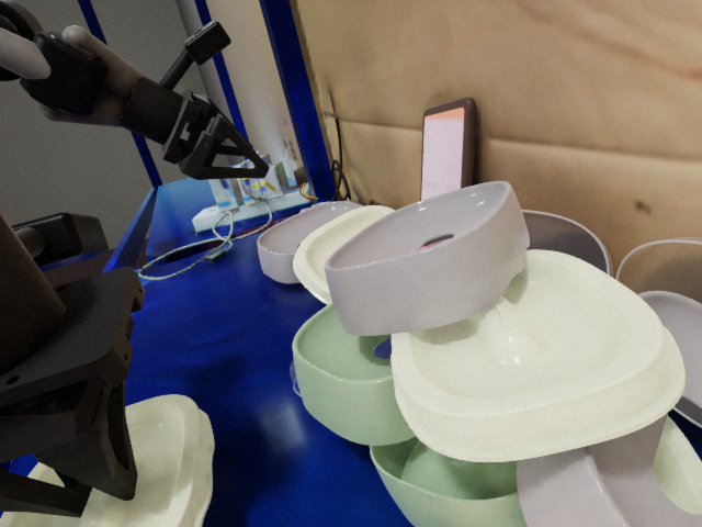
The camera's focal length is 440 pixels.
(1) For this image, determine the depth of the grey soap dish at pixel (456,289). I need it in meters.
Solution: The camera is 0.183 m from the grey soap dish at pixel (456,289).
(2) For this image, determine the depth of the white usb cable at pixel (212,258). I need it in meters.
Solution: The camera is 0.631 m from the white usb cable at pixel (212,258).
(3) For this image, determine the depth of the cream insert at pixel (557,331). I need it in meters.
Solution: The camera is 0.175 m from the cream insert at pixel (557,331).
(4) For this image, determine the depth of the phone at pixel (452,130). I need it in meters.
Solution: The camera is 0.344 m from the phone at pixel (452,130).
